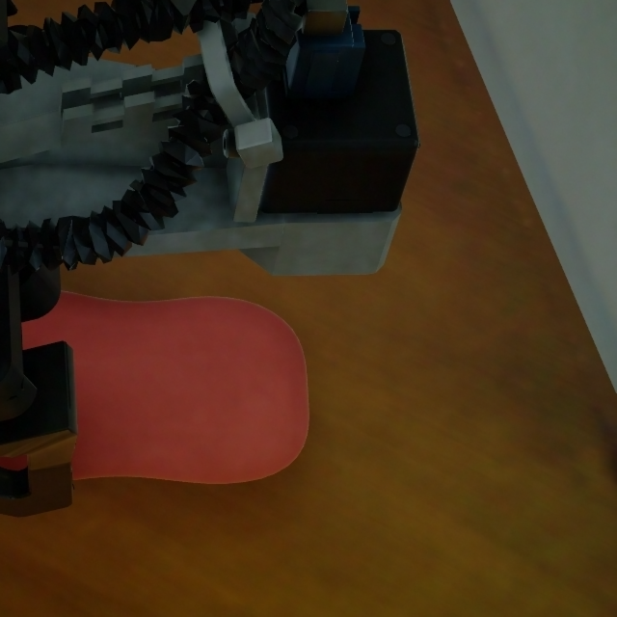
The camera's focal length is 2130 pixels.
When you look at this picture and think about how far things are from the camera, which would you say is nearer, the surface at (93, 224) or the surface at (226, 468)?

The surface at (93, 224).

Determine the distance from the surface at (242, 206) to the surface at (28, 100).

Roughly 4.9 cm.

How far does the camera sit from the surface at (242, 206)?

Roughly 41.7 cm.

